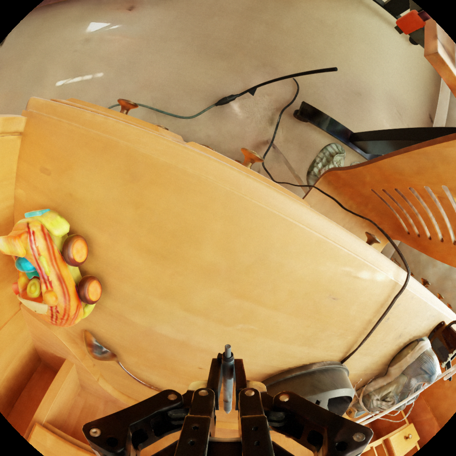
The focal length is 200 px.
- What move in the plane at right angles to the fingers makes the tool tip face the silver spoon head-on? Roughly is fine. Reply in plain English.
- 6 inches left and 2 inches down.
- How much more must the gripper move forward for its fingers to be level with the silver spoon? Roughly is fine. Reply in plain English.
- 3 inches or so.
